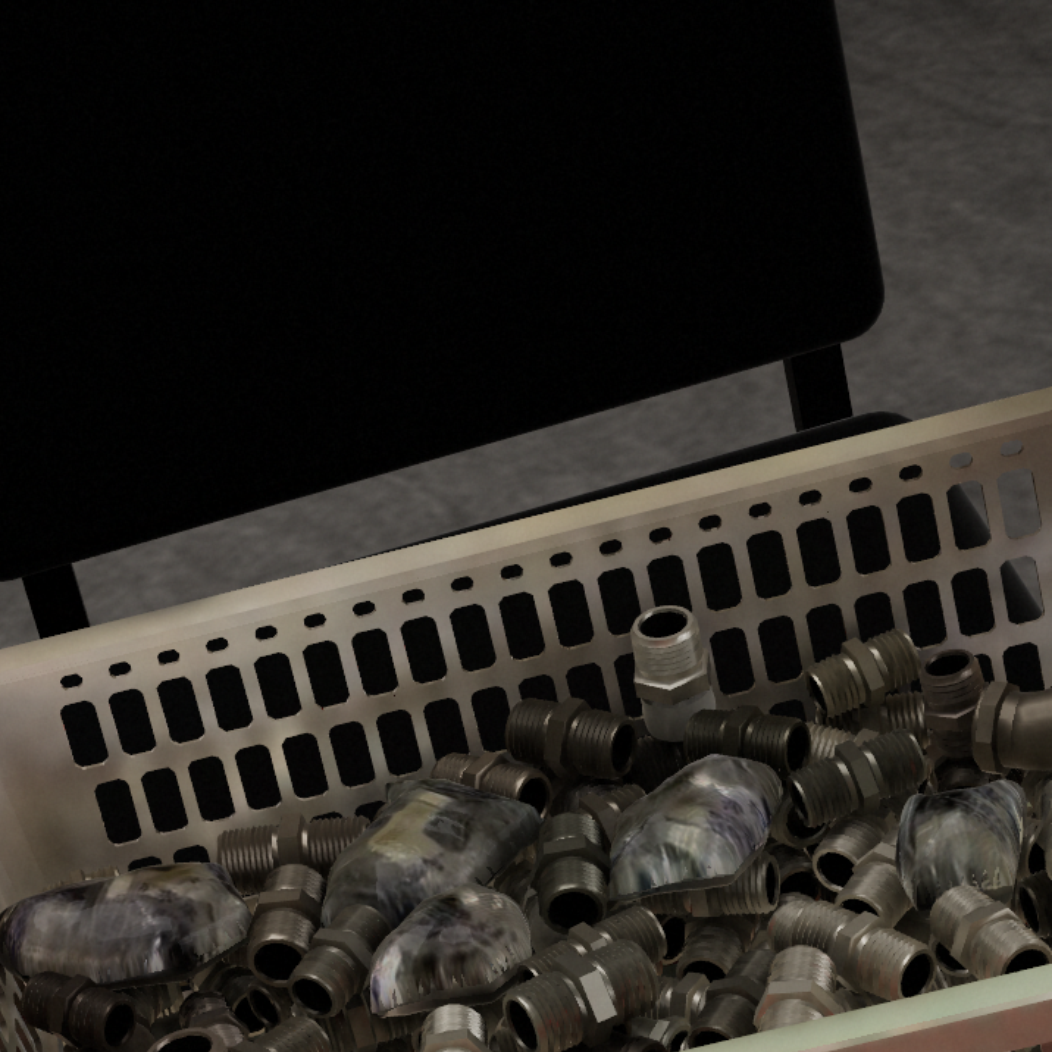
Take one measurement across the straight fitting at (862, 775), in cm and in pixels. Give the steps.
True span ≈ 4.3 cm
Opposite edges: (792, 803), (920, 752)
Span in pixels = √((920 - 792)² + (803 - 752)²) = 138 px
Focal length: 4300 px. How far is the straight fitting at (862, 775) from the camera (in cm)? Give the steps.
Depth = focal length × true span / span in pixels = 4300 × 4.3 / 138 = 134.0 cm
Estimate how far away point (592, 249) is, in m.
1.780
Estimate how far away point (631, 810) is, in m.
1.329
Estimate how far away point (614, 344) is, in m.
1.804
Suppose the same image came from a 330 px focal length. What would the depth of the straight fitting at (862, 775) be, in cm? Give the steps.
Depth = focal length × true span / span in pixels = 330 × 4.3 / 138 = 10.3 cm
